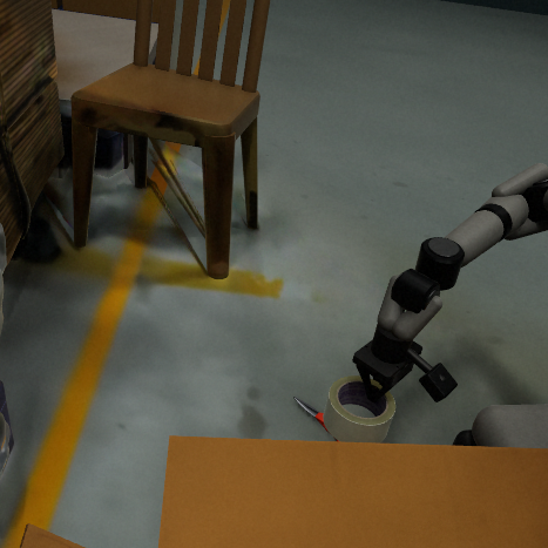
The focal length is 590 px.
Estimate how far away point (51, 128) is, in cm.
153.5
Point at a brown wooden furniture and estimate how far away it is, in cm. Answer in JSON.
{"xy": [218, 117], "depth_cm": 136.9}
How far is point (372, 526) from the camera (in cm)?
72.1
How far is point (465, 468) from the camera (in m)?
0.788
